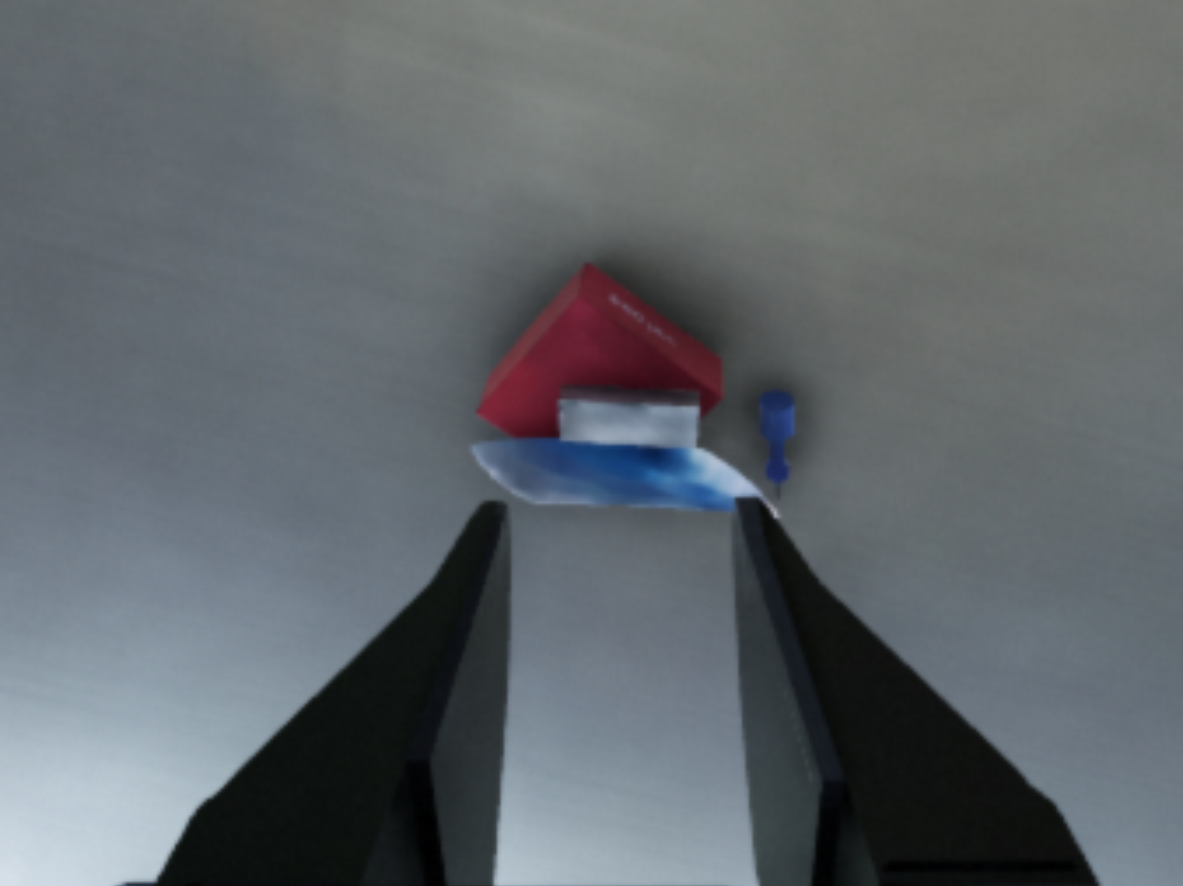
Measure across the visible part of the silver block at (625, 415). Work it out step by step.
Actual span ≈ 2.9 cm
Endpoints: (560, 412), (695, 419)
Span in the image = √((695 − 560)² + (419 − 412)²) = 135 px
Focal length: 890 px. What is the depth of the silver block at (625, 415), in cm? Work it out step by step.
Distance from the camera = focal length × actual span / span in the image = 890 × 2.9 / 135 = 19.1 cm
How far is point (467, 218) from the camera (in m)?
0.195
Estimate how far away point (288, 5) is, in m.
0.173
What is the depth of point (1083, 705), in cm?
26.6
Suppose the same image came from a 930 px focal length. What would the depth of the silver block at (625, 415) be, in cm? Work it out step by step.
Distance from the camera = focal length × actual span / span in the image = 930 × 2.9 / 135 = 20.0 cm
